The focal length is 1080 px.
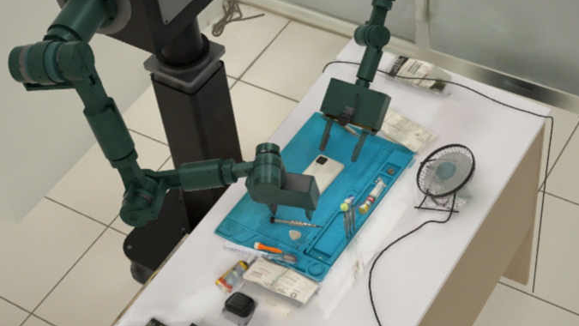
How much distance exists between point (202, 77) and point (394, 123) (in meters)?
0.51

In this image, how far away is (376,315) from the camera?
2.39 metres

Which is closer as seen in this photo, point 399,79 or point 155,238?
point 399,79

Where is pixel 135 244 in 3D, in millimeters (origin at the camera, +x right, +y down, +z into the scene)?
(-442, 232, 3084)

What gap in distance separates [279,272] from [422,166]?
17.67 inches

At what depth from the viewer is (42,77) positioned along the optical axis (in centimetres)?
209.0

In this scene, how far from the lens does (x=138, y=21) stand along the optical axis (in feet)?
7.69

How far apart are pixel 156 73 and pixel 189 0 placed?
0.26 m

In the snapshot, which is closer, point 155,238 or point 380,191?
point 380,191

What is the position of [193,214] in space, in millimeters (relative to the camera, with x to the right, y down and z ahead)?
(-268, 142, 3007)

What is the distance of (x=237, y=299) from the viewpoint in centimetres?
243.4

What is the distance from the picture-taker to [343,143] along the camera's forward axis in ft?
9.03

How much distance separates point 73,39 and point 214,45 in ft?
1.88

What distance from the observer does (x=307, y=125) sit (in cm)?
280.6

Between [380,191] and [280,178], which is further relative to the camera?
[380,191]

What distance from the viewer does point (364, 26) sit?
8.768ft

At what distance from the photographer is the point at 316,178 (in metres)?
2.67
